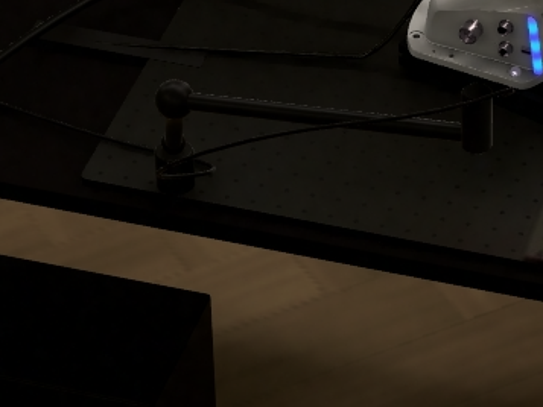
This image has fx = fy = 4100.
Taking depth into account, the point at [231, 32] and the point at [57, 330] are 45 cm apart.
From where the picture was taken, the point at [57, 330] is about 497 cm away.
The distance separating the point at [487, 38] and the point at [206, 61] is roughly 34 cm.
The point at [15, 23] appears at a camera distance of 483 cm.
